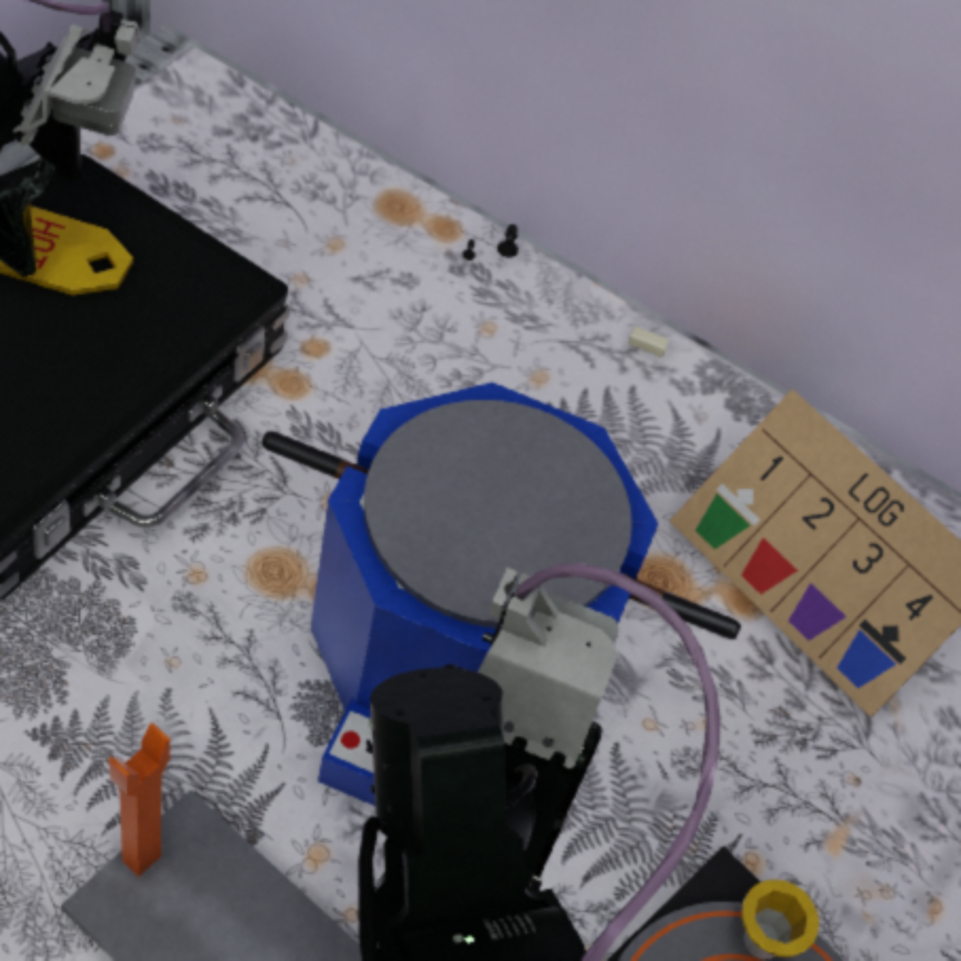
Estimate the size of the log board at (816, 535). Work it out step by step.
True span ≈ 19.4 cm
Edges: (730, 455), (937, 647)
Span in pixels = √((937 - 730)² + (647 - 455)²) = 282 px
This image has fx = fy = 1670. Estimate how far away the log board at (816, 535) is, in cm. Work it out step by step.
Depth = focal length × true span / span in pixels = 1670 × 19.4 / 282 = 114.9 cm
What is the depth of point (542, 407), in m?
1.044
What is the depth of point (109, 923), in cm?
94.7
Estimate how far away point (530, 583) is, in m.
0.752
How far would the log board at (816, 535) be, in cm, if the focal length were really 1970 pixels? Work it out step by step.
Depth = focal length × true span / span in pixels = 1970 × 19.4 / 282 = 135.5 cm
